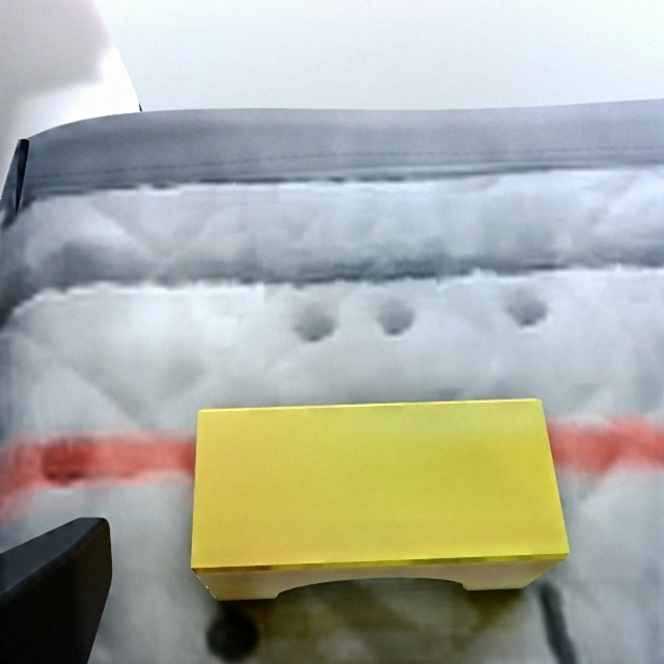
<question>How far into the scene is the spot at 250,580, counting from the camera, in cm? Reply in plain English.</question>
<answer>Along the camera's viewing axis, the spot at 250,580 is 12.2 cm out.</answer>
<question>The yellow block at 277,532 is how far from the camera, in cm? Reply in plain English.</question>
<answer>From the viewpoint of this photo, the yellow block at 277,532 is 11.7 cm away.</answer>
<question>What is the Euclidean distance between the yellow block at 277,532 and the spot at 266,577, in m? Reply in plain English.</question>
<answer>The actual distance between the yellow block at 277,532 and the spot at 266,577 is close to 0.009 m.</answer>
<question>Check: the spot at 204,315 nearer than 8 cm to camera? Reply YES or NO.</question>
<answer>NO</answer>
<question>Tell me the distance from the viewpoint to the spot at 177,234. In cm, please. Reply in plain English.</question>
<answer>Relative to the camera, the spot at 177,234 sits at a depth of 17.9 cm.</answer>
